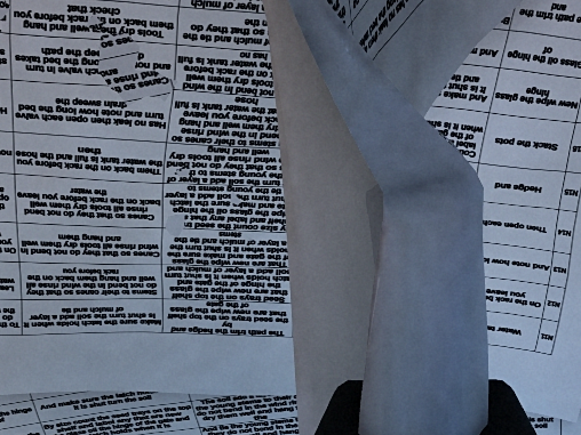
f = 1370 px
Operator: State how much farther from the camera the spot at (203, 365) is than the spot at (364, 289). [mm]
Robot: 337
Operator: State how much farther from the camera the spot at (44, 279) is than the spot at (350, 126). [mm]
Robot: 341
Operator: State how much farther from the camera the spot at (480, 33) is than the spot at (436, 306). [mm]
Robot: 258
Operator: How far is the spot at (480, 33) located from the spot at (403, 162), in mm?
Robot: 262
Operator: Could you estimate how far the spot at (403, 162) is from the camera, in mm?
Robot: 107
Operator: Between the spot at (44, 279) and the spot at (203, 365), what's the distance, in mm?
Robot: 64
